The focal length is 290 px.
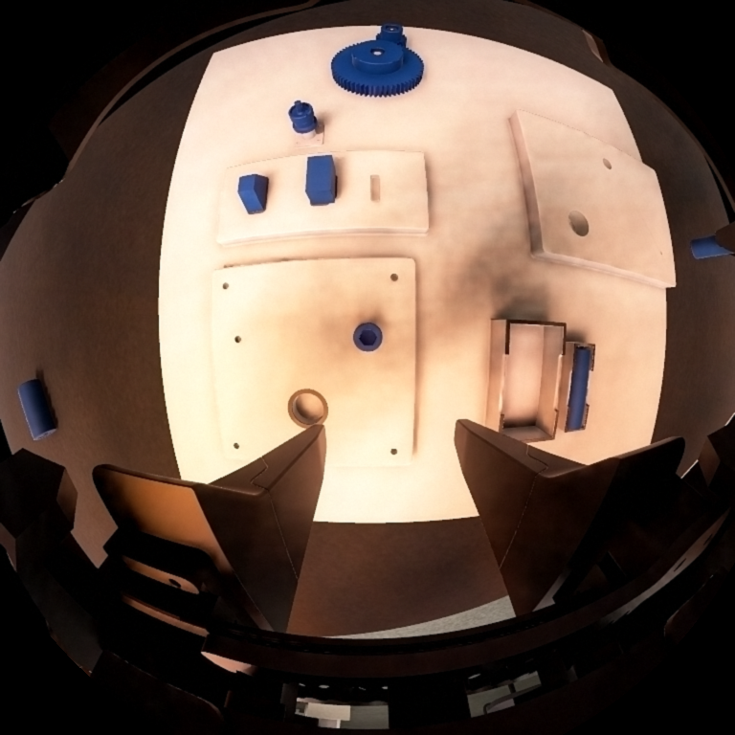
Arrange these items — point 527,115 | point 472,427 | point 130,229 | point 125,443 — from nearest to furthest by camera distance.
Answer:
1. point 472,427
2. point 527,115
3. point 130,229
4. point 125,443

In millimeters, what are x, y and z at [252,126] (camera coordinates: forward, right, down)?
(130, -75, -157)

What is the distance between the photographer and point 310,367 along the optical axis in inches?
5.64

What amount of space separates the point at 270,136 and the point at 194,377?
0.159m

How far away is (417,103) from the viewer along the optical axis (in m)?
0.127

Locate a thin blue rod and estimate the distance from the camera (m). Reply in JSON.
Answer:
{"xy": [576, 404], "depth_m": 0.139}

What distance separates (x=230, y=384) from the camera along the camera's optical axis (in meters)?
0.145

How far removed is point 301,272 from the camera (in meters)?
0.136

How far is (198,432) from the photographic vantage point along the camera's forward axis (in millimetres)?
159

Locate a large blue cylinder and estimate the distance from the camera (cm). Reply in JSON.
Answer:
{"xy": [48, 426], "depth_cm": 15.7}

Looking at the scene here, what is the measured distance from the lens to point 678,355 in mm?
153

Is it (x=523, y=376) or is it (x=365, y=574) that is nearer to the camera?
(x=523, y=376)

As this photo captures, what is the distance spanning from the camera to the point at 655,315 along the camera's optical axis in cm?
14.2

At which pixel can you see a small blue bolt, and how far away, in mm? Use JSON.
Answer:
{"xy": [364, 339], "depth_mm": 127}

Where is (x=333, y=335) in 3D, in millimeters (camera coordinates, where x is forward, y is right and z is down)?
(141, -17, -16)

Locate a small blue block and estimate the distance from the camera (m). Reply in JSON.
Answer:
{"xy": [256, 190], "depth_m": 0.118}

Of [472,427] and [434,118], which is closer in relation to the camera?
[472,427]

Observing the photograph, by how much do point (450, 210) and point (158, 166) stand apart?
0.710 feet

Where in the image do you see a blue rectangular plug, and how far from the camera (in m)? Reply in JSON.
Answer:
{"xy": [325, 188], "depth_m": 0.115}

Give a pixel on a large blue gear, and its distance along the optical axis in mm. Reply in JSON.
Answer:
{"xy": [403, 69], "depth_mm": 113}

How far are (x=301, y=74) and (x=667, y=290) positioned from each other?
1.116 ft

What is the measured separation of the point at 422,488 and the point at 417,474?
0.011 meters

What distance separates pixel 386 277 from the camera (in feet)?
0.447
